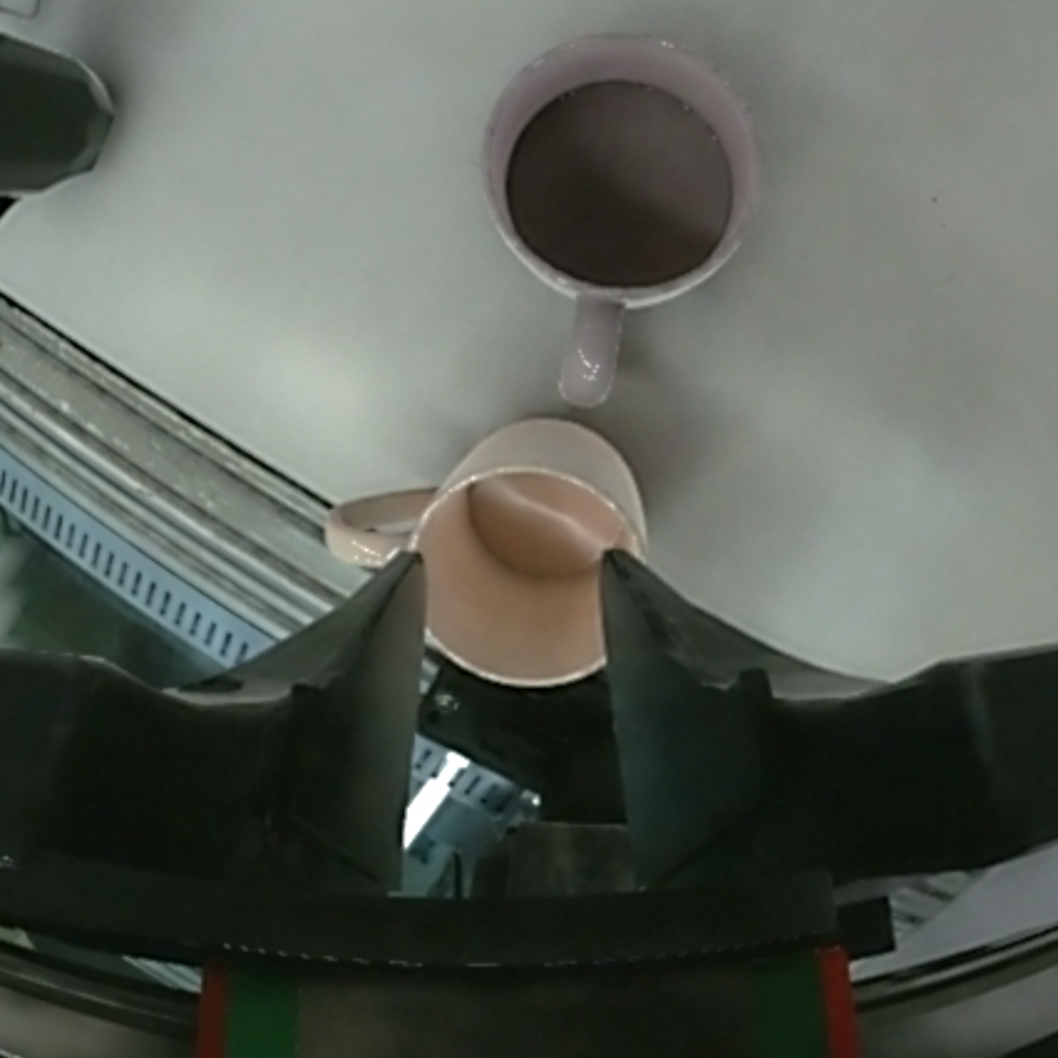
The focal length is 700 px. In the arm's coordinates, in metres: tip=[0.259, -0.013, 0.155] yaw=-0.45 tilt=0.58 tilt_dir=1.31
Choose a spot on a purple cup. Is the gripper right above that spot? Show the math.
Purple cup: pixel (649, 199)
Where the gripper would land: (566, 391)
Gap right in the image ≈ 0.037 m
Gap up in the image ≈ 0.086 m
Image right, in the arm's axes = (cos(yaw), sin(yaw)) = (cos(-0.45), sin(-0.45)) = (0.900, -0.435)
Image up, in the arm's axes = (-sin(yaw), cos(yaw)) = (0.435, 0.900)
Move = gap right * image right + gap up * image up = 0.037 * (0.900, -0.435) + 0.086 * (0.435, 0.900) = (0.071, 0.061) m
New position = tip + move = (0.259, -0.013) + (0.071, 0.061) = (0.330, 0.048) m
Distance to move = sqrt(0.071^2 + 0.061^2) = 0.094 m
Lined up (within 0.02 m)? 0.094 >= 0.02, so no
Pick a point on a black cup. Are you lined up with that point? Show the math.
Black cup: pixel (43, 120)
Where the gripper would land: (566, 391)
Gap right in the image ≈ -0.223 m
Gap up in the image ≈ 0.146 m
Image right, in the arm's axes = (cos(yaw), sin(yaw)) = (cos(-0.45), sin(-0.45)) = (0.900, -0.435)
Image up, in the arm's axes = (-sin(yaw), cos(yaw)) = (0.435, 0.900)
Move = gap right * image right + gap up * image up = -0.223 * (0.900, -0.435) + 0.146 * (0.435, 0.900) = (-0.137, 0.228) m
New position = tip + move = (0.259, -0.013) + (-0.137, 0.228) = (0.122, 0.215) m
Distance to move = sqrt((-0.137)^2 + 0.228^2) = 0.266 m
Lined up (within 0.02 m)? 0.266 >= 0.02, so no
